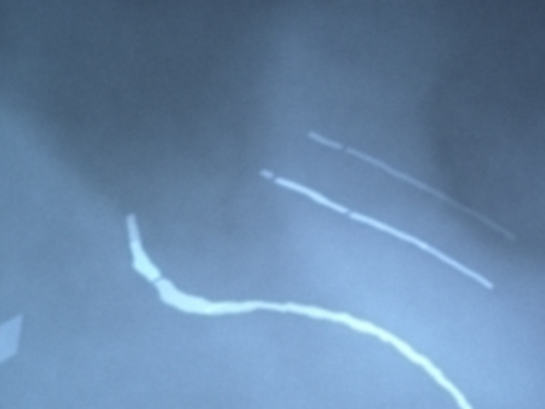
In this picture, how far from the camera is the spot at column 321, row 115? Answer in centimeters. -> The distance between the lens and the spot at column 321, row 115 is 15.9 centimeters.
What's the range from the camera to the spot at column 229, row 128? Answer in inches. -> The camera sees the spot at column 229, row 128 at a depth of 6.2 inches.
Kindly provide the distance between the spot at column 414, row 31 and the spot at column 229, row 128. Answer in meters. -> distance from the spot at column 414, row 31 to the spot at column 229, row 128 is roughly 0.032 meters
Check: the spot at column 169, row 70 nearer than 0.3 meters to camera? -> yes
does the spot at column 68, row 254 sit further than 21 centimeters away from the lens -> no
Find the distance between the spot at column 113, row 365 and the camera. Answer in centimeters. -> Along the camera's viewing axis, the spot at column 113, row 365 is 14.0 centimeters out.
